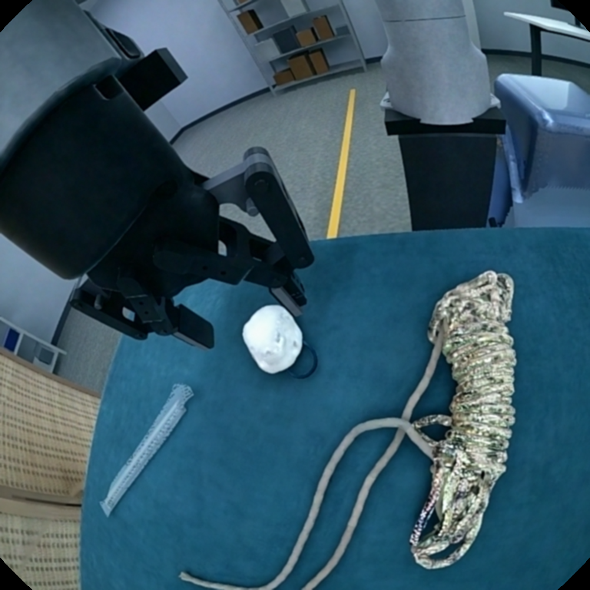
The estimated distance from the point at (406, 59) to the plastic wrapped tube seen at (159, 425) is 49.2 cm.
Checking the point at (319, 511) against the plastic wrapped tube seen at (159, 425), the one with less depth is the point at (319, 511).
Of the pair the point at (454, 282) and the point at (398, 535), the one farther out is the point at (454, 282).
